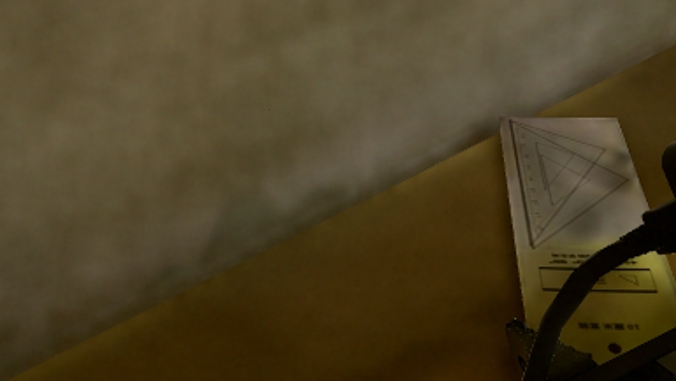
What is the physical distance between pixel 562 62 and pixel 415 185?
0.150 meters

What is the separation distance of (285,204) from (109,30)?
0.424ft

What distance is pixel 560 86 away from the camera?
43.9cm

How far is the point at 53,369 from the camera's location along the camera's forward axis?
11.45 inches

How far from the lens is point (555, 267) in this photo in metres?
0.303

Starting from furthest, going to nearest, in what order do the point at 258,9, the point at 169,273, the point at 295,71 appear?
1. the point at 169,273
2. the point at 295,71
3. the point at 258,9

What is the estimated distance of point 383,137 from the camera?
366 mm

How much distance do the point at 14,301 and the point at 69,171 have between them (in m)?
0.065

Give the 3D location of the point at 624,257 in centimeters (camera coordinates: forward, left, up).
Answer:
(16.6, -7.8, -1.8)

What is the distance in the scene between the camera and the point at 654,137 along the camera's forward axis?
0.379m

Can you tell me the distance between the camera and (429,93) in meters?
0.368

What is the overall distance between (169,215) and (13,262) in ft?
0.212

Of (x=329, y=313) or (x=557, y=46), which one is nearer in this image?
(x=329, y=313)

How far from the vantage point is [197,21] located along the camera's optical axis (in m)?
0.271

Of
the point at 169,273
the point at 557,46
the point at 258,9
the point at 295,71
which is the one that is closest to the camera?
the point at 258,9

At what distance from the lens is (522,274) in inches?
11.85

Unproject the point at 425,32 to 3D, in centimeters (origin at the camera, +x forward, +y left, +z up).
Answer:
(34.2, -4.7, 8.3)

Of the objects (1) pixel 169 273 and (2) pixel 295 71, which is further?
(1) pixel 169 273

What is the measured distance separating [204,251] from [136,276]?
34 mm

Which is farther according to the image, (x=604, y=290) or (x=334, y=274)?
(x=334, y=274)

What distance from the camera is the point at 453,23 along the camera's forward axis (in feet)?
1.147

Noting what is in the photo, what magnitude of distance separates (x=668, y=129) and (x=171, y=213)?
296 millimetres

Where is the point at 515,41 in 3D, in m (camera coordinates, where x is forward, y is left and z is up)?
(0.386, -0.108, 0.091)
